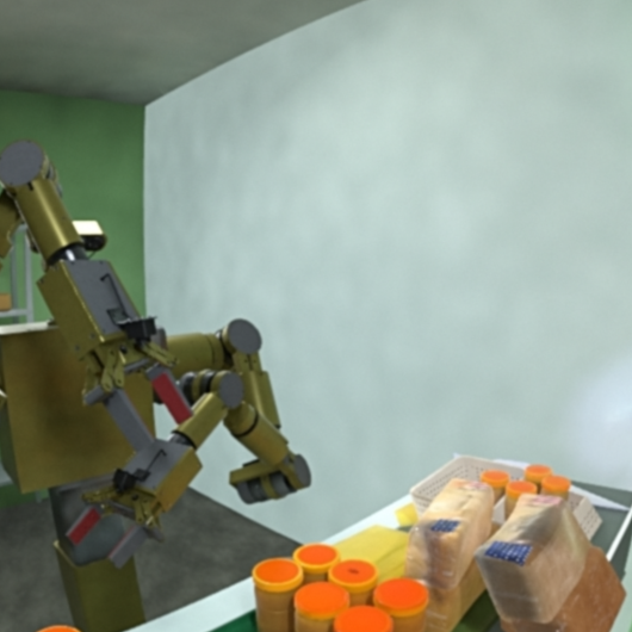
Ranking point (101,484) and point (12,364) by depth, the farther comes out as point (101,484).
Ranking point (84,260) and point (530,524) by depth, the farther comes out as point (530,524).
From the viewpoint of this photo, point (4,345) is 79.1 cm away.
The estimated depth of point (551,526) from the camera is 69.8 cm.
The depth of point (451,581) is 68.8 cm.
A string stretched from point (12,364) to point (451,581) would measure 79.0 cm.
